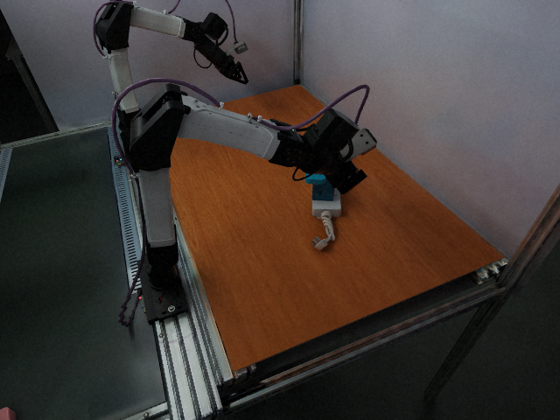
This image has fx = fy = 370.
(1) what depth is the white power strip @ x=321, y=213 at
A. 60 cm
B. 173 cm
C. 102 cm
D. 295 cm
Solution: C. 102 cm
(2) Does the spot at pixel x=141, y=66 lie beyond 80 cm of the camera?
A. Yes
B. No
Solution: A. Yes
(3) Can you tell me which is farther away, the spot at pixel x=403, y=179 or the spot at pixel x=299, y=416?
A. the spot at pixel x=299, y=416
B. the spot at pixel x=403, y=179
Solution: A. the spot at pixel x=299, y=416
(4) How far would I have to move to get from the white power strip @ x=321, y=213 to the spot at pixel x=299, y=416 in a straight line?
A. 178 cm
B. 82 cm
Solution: B. 82 cm
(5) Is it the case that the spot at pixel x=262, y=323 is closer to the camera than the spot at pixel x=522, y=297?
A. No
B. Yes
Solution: B. Yes
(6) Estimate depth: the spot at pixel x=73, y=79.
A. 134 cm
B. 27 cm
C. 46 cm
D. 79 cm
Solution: A. 134 cm
